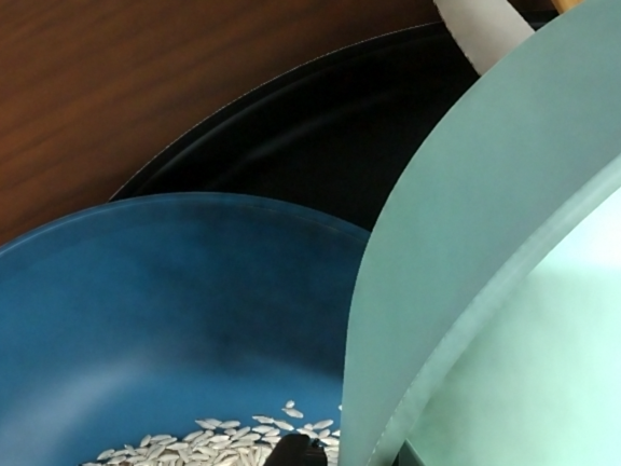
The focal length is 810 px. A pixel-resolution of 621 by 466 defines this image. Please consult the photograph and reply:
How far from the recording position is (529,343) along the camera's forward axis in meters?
0.12

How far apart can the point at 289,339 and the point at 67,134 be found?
0.372 feet

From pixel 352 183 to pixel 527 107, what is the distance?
7.47 inches

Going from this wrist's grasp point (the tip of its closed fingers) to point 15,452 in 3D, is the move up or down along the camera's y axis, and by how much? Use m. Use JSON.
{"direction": "down", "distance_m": 0.039}

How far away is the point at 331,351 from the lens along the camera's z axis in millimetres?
240

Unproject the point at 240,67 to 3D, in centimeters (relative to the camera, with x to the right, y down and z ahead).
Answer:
(-2.4, -5.8, 28.4)

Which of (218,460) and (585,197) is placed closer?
(585,197)

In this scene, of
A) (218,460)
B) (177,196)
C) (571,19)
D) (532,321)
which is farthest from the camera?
(218,460)

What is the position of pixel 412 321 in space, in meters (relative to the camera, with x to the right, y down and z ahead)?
(0.008, 0.007, 0.066)

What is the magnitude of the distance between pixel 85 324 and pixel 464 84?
14.1cm

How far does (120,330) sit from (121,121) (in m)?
0.08

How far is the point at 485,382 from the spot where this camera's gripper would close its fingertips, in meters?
0.04

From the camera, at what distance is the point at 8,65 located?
0.30 meters

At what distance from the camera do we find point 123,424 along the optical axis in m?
0.25

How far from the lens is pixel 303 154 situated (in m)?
0.27

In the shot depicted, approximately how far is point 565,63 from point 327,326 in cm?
17.1

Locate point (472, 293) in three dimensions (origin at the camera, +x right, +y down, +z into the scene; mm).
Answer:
(11, 4, 57)

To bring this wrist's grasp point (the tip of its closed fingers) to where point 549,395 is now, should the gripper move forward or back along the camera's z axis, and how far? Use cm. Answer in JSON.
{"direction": "forward", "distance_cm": 3.3}

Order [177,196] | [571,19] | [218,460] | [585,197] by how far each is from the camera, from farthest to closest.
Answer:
[218,460]
[177,196]
[571,19]
[585,197]

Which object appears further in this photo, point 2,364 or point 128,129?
point 128,129

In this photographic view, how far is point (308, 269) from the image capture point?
0.749 feet

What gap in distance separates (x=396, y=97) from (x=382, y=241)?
183mm

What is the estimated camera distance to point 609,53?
68 millimetres

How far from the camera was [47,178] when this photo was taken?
285 millimetres

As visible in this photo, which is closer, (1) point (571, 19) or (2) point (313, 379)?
(1) point (571, 19)

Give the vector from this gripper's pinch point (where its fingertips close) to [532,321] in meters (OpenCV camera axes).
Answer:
(0.027, -0.014, 0.025)

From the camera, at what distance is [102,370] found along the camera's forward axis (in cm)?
25.0
